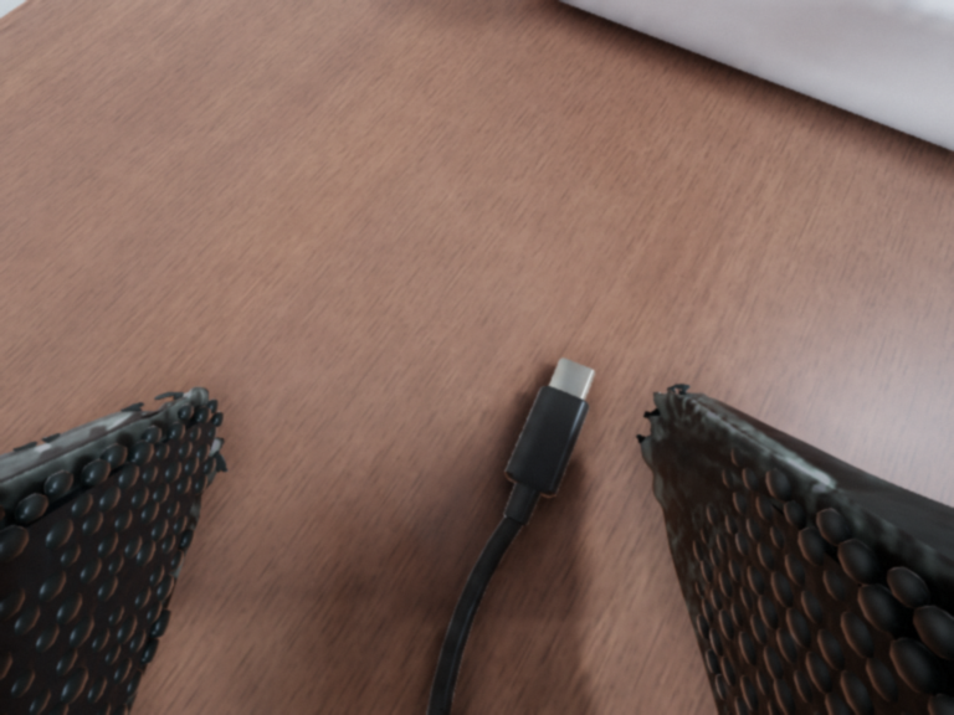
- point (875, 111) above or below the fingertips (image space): Above
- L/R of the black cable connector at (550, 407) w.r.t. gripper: Right
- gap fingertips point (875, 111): 14.8 centimeters
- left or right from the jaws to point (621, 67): Right
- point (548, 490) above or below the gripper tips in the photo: Below
